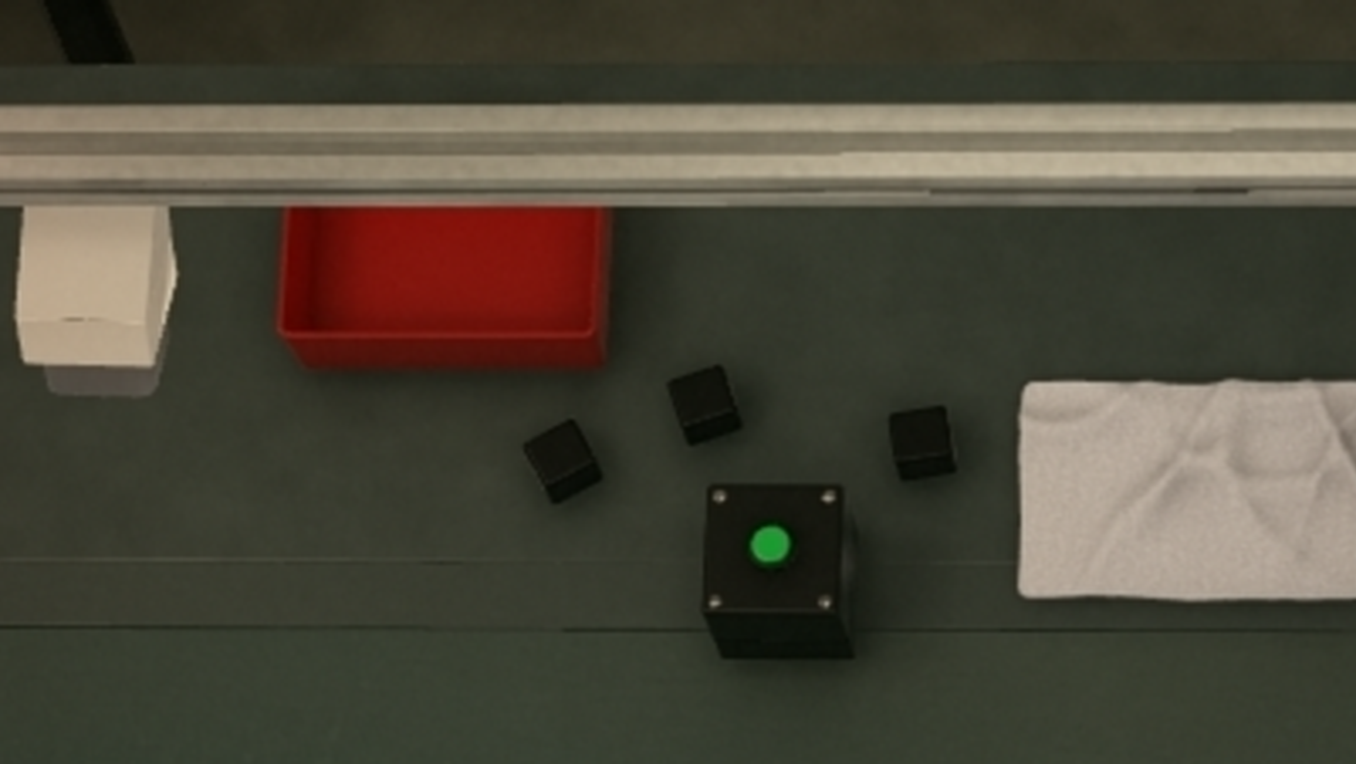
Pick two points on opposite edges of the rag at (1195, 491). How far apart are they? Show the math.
True size: about 11.2 cm
Opposite edges: (1195, 385), (1195, 600)
Size in the image = 600 - 385 = 215 px
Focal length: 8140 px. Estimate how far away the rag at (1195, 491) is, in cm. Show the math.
Depth = focal length * true size / size in the image = 8140 * 11.2 / 215 = 424.0 cm
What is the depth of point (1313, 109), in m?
2.971
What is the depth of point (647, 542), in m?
4.062
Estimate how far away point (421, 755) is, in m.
4.043
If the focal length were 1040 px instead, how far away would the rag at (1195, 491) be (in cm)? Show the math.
Depth = focal length * true size / size in the image = 1040 * 11.2 / 215 = 54.2 cm
